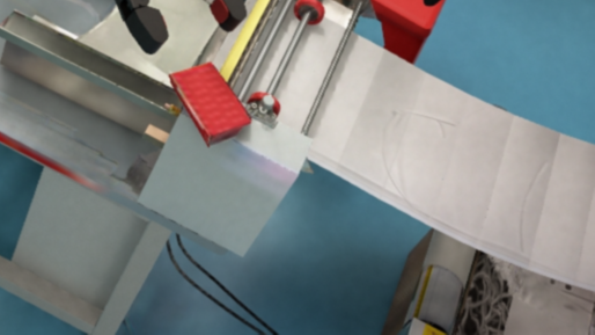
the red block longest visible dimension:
0.12 m.
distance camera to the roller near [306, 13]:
1.84 m.
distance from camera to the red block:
1.59 m.
